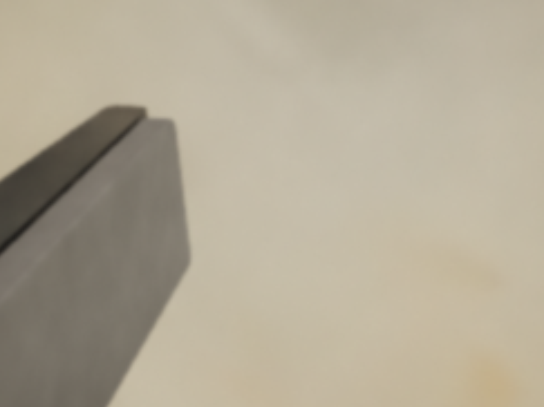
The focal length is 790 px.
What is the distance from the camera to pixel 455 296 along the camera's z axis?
247 mm

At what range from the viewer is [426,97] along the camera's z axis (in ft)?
0.773

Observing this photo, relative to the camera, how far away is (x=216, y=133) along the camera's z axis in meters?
0.257

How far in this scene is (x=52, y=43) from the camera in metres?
0.265

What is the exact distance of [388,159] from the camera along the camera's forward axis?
243 mm

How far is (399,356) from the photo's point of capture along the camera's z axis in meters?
0.258

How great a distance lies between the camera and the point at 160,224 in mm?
84

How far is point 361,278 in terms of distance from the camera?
0.255 m

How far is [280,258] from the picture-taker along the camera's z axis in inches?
10.27
